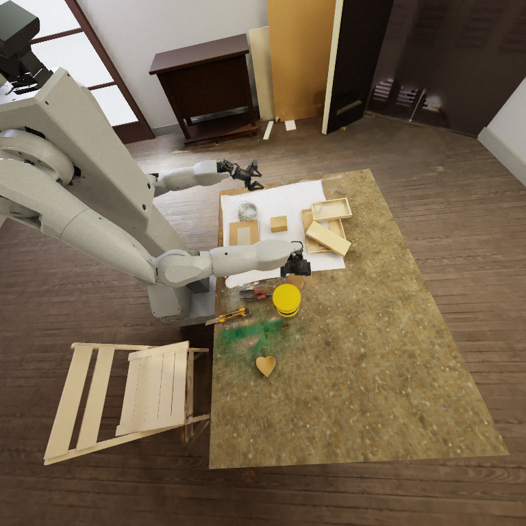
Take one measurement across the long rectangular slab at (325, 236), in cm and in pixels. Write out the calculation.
Physical size: about 22.8 cm
Edge pixels: (309, 227), (347, 250)
Size in the image = sqrt((347 - 309)^2 + (250 - 227)^2) = 44 px
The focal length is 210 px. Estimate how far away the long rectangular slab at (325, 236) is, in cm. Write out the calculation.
Distance = focal length * physical size / size in the image = 210 * 22.8 / 44 = 108.8 cm
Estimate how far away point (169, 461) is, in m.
1.376
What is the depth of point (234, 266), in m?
0.711
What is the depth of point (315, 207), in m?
1.202
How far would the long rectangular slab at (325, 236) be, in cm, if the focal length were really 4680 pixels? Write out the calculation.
Distance = focal length * physical size / size in the image = 4680 * 22.8 / 44 = 2425.1 cm
